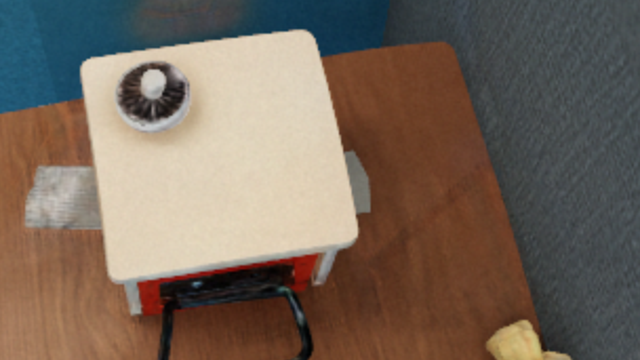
| spatial distance the cream drawer box seen at (196, 180) to point (382, 205) | 0.169 metres. |
| depth difference (point (350, 104) farther than the cream drawer box seen at (196, 180)) | 0.149 metres. |
| point (217, 158) z distance from camera | 0.600 metres. |
